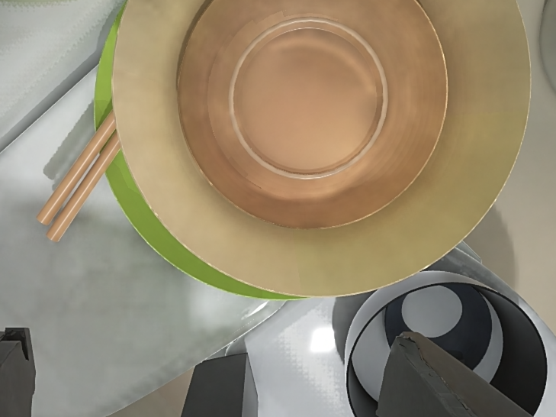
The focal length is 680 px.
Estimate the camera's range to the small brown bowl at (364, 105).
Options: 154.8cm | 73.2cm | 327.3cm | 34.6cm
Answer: 34.6cm
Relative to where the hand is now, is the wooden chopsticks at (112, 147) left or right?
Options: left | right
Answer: left
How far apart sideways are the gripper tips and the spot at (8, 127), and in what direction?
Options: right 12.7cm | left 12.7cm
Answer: left 12.7cm
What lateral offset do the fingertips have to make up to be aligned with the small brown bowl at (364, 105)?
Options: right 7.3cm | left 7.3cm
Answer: right 7.3cm
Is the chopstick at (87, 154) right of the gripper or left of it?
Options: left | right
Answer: left
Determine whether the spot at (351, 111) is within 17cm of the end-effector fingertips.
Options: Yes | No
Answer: No
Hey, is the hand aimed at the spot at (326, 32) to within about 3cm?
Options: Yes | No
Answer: No
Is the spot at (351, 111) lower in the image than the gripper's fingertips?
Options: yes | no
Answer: no
